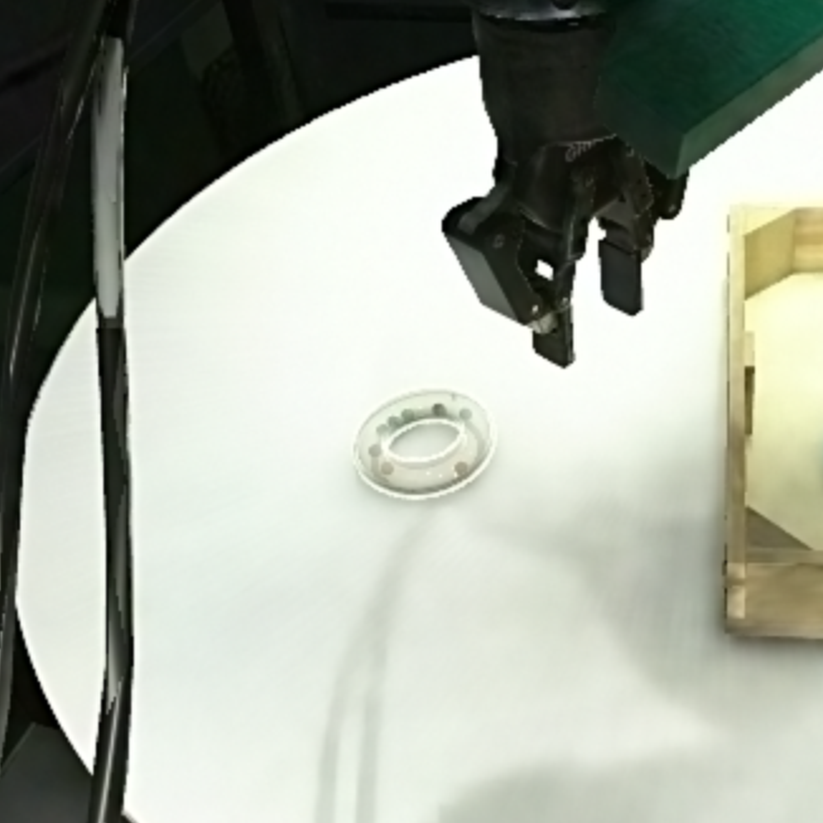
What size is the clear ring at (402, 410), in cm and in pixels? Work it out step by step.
True size ≈ 8.1 cm
Opposite edges: (353, 456), (494, 427)
Size in pixels = √((494 − 353)² + (456 − 427)²) = 144 px
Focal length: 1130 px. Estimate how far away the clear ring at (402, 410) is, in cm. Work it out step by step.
Depth = focal length × true size ÷ size in pixels = 1130 × 8.1 ÷ 144 = 63.6 cm
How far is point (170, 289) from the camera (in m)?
0.830
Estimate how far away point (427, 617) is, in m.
0.569
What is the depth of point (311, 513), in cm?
63.5
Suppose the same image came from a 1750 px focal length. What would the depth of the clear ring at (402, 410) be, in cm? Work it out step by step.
Depth = focal length × true size ÷ size in pixels = 1750 × 8.1 ÷ 144 = 98.4 cm
